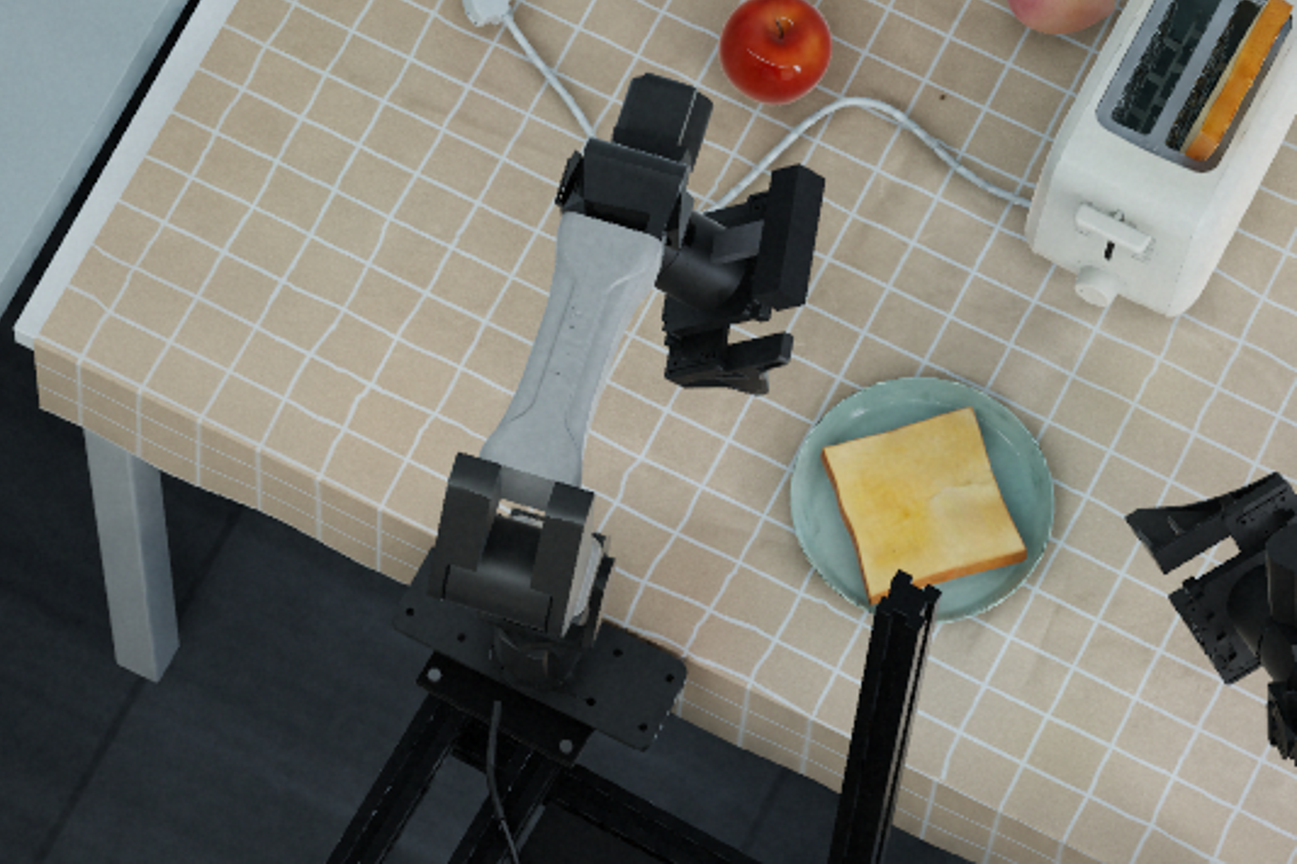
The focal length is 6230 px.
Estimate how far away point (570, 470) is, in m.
3.86
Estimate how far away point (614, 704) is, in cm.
426.4
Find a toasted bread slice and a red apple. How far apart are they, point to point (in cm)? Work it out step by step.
Toasted bread slice: pixel (1249, 62), depth ~ 424.3 cm
Red apple: pixel (758, 64), depth ~ 439.6 cm
Offset across the image ~ 32.9 cm
Depth offset = 439.6 - 424.3 = 15.3 cm
Distance = sqrt(offset across the image**2 + depth offset**2) = sqrt(32.9**2 + 15.3**2) = 36.3 cm
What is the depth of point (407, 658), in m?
5.08
